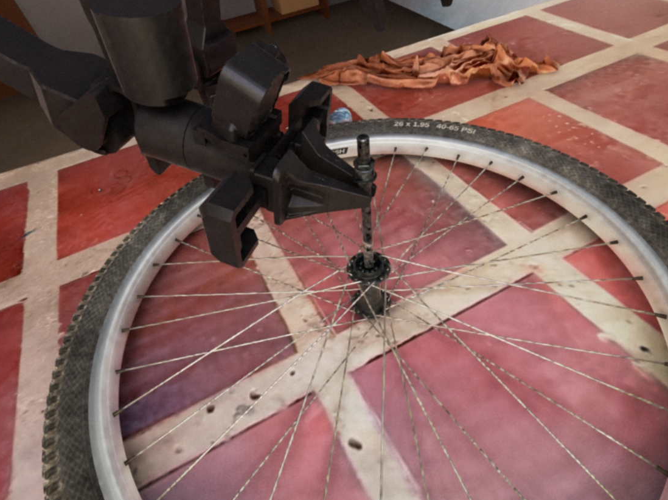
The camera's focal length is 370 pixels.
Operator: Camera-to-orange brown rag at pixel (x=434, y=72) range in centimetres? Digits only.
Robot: 71.1
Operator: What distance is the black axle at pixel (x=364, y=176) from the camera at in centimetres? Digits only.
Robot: 27.7
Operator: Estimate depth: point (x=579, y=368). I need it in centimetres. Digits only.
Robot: 34.9
